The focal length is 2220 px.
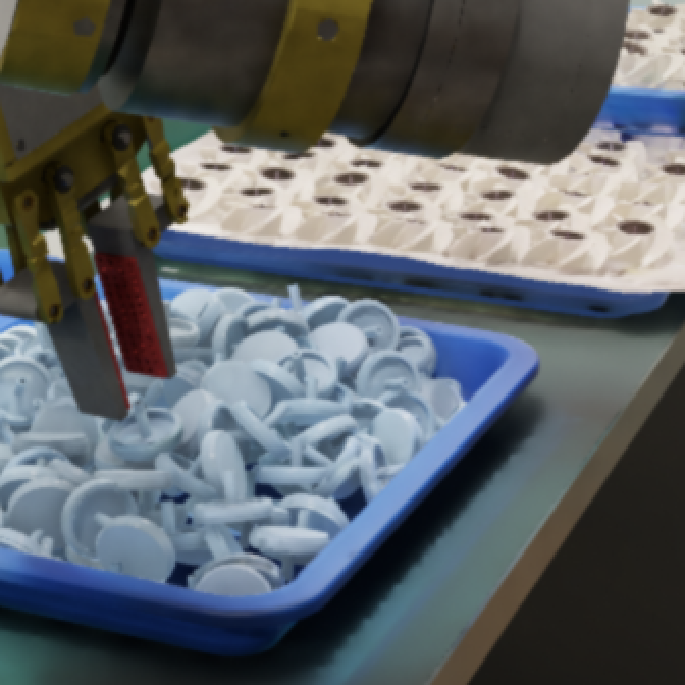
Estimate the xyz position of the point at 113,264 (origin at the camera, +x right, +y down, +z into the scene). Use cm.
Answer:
(-9.2, -3.1, 88.9)

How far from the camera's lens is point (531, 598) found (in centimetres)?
254.8

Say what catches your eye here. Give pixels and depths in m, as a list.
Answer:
- rotor [482,245]: 1.216 m

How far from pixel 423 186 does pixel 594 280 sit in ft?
0.53

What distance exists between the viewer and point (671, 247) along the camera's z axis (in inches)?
49.08

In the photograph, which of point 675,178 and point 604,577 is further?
point 604,577

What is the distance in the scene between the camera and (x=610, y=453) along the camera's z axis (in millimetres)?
1080

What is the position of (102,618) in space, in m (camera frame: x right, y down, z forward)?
(-0.092, 0.106, 0.853)

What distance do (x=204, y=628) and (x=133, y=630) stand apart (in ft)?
0.11

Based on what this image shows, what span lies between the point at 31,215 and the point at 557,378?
0.39 m

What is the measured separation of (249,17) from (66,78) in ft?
0.15

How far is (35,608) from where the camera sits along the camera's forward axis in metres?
0.86

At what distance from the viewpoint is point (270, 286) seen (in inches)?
49.49

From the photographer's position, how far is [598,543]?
2.69m

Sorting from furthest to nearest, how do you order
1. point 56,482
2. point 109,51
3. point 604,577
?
point 604,577 → point 56,482 → point 109,51

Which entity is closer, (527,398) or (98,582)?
(98,582)

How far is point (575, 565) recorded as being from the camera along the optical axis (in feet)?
8.64

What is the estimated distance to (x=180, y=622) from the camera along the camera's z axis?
838 mm
